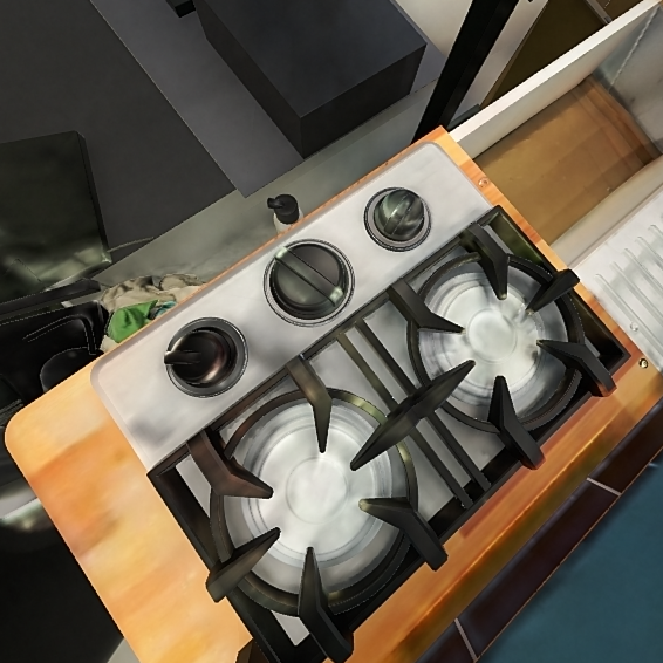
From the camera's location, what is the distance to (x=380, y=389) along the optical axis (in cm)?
14.3

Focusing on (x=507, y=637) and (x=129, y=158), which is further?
(x=129, y=158)

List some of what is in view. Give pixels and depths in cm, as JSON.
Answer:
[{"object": "stove knob", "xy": [403, 207], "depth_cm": 14.4}]

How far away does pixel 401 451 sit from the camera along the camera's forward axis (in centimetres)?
13.5

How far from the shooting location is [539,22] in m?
0.511

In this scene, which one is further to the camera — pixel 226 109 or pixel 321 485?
pixel 226 109

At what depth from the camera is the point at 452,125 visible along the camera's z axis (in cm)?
75.9

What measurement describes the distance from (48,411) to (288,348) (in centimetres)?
16.1

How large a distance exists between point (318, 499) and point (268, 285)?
133 mm

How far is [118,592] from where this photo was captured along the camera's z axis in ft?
0.512

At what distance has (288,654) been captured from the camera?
13.8 centimetres

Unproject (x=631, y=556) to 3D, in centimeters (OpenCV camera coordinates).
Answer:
(13.3, 9.8, 10.2)

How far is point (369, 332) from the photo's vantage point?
0.145 meters

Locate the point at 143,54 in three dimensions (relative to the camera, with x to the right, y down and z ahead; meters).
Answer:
(-0.637, -0.957, 0.772)

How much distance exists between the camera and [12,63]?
752 mm

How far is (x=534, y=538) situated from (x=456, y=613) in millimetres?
71

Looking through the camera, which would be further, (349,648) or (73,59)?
(73,59)

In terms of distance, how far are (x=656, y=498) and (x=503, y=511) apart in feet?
0.256
